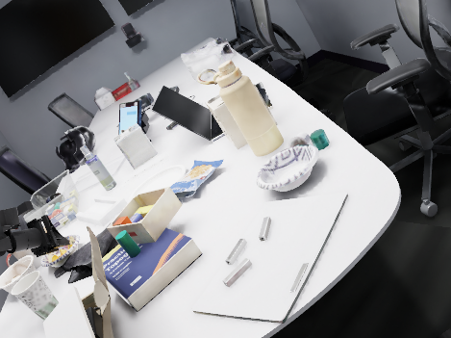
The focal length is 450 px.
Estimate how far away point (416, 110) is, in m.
1.431
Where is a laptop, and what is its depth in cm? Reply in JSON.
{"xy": [184, 112], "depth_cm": 160.0}
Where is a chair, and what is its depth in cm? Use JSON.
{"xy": [385, 105], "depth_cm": 166.9}
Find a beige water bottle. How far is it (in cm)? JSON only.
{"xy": [243, 92], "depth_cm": 109.7}
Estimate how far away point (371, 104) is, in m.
1.750
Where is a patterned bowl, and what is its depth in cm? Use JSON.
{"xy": [288, 161], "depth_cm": 100.7}
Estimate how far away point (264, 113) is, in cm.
112.6
